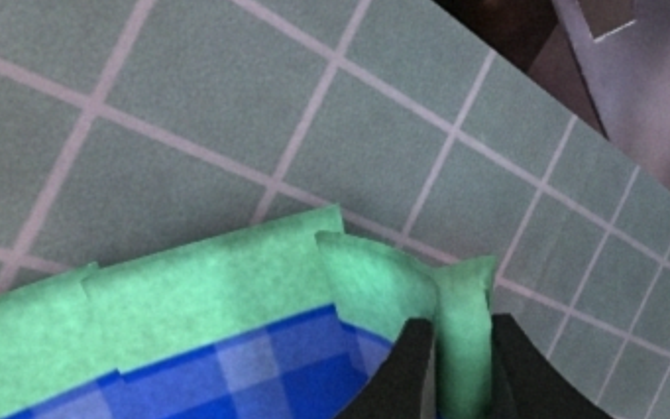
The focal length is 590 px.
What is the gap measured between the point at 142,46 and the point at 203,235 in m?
0.05

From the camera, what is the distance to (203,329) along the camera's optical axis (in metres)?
0.16

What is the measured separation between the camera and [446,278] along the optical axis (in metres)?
0.13

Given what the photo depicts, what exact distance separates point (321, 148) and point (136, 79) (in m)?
0.05

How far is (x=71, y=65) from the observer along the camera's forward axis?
14.4cm

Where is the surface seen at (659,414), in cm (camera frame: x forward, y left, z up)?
(28.6, -17.2, -10.9)

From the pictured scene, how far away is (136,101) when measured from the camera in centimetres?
15.1

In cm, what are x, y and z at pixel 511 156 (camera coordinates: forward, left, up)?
(20.1, -6.4, 1.9)

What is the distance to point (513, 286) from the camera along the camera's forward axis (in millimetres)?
218

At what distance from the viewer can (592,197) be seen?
0.22 metres

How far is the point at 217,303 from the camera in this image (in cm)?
16.3

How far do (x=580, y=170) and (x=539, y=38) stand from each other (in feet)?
1.44

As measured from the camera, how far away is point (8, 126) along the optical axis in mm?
143

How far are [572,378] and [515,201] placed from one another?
0.316ft

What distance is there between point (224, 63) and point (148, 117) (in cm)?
2.3

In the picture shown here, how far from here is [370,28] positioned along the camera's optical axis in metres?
0.17

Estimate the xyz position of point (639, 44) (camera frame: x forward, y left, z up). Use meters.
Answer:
(0.373, -0.212, 0.114)
